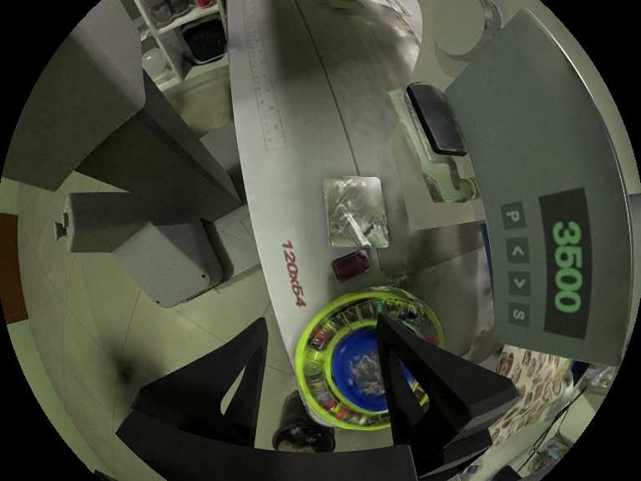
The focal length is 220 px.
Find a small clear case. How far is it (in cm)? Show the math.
Pixel: (350, 215)
Edge pixels: (352, 176), (359, 247)
Apparent size = sqrt((359 - 352)^2 + (247 - 176)^2) = 71 px
True size: about 6.4 cm
Distance = focal length * true size / apparent size = 220 * 6.4 / 71 = 19.8 cm
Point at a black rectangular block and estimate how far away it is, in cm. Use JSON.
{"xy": [436, 146], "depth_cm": 9.1}
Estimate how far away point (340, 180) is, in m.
0.20
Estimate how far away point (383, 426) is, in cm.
17.9
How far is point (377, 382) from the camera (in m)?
0.18
